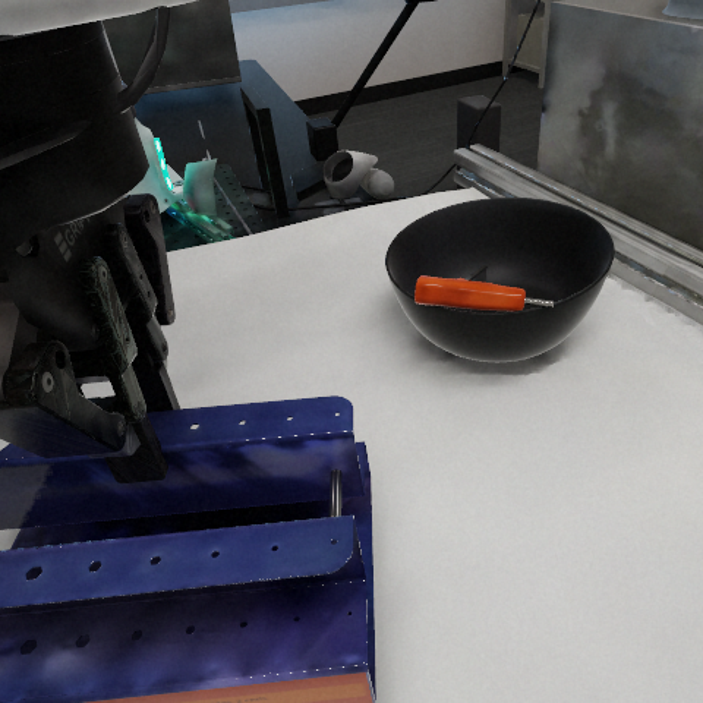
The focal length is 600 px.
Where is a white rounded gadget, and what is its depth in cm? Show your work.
Location: (341, 173)
Endpoints: (322, 173), (390, 175)
Apparent span = √((390 − 322)² + (175 − 173)²) = 68 px
Physical span ≈ 10.0 cm
Depth = focal length × physical span ÷ apparent span = 600 × 10.0 ÷ 68 = 88.2 cm
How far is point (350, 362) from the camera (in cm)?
46.4
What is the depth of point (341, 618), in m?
0.244
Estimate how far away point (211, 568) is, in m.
0.213
